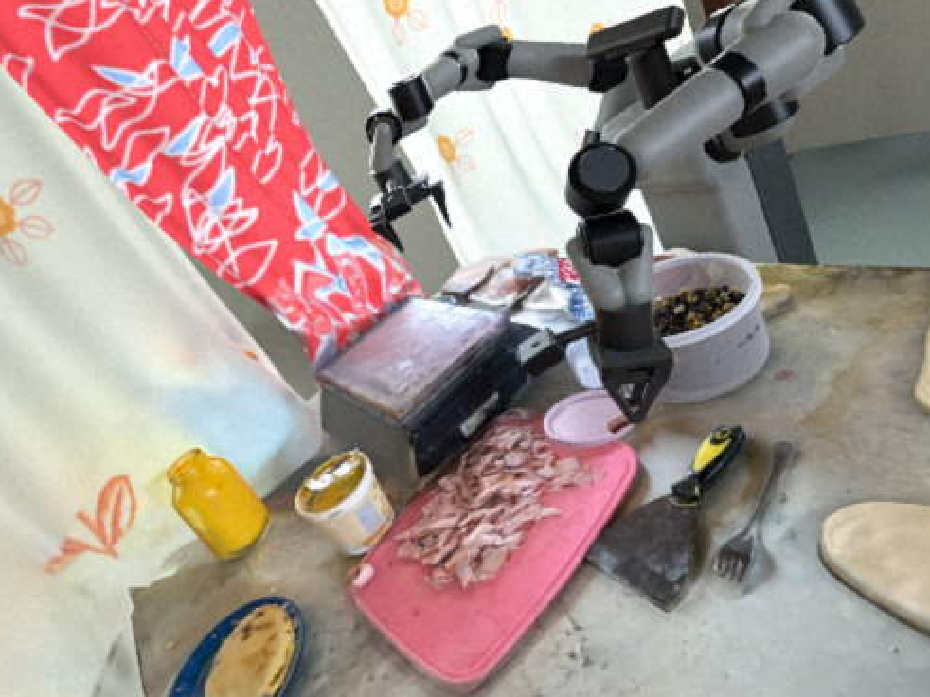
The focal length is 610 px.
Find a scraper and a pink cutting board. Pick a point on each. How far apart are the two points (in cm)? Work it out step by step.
Scraper: at (637, 548), depth ≈ 60.5 cm
Pink cutting board: at (455, 635), depth ≈ 61.9 cm
Gap across the image ≈ 20.3 cm
Depth gap = 61.9 - 60.5 = 1.4 cm
Straight-line distance = √(gap across the image² + depth gap²) = √(20.3² + 1.4²) = 20.3 cm
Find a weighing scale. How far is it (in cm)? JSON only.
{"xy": [389, 351], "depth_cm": 101.4}
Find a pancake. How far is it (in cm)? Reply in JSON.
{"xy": [250, 652], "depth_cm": 70.5}
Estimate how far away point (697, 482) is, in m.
0.623
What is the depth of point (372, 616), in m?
0.692
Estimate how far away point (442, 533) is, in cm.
72.0
